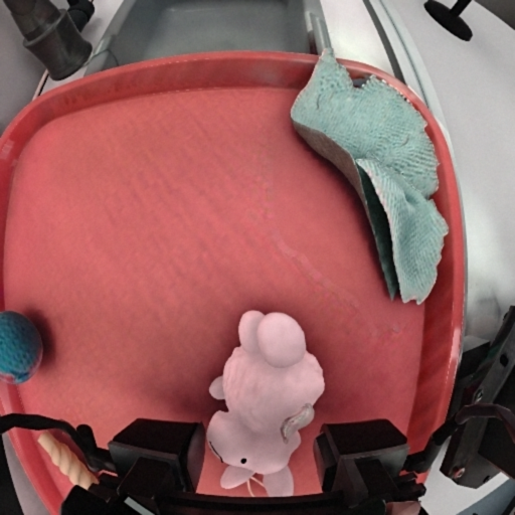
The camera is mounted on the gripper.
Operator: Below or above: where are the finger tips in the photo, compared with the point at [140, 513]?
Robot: above
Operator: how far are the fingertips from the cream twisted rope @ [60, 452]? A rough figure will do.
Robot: approx. 0.13 m
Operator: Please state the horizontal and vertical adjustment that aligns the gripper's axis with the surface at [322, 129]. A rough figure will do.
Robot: 0.03 m right / 0.15 m up
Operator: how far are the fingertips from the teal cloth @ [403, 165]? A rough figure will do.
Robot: approx. 0.15 m
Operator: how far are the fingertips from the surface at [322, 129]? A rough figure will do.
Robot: approx. 0.15 m
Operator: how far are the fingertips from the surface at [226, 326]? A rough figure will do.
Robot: approx. 0.05 m
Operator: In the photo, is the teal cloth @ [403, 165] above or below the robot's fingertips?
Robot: above
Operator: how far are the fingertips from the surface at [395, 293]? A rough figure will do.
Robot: approx. 0.10 m
